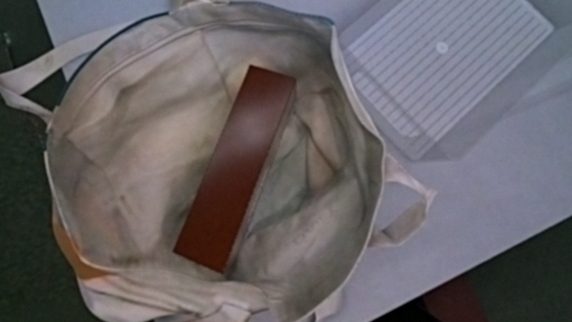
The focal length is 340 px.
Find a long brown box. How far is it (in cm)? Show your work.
Pixel: (219, 195)
Opposite edges: (200, 265), (279, 73)
Apparent size = sqrt((279 - 200)^2 + (265 - 73)^2) = 208 px
Actual size: about 18.0 cm
Depth = focal length * actual size / apparent size = 340 * 18.0 / 208 = 29.4 cm
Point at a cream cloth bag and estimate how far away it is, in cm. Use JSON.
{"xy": [107, 179], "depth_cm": 33.2}
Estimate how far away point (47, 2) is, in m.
0.40
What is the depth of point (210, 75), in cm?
35.3
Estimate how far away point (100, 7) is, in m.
0.41
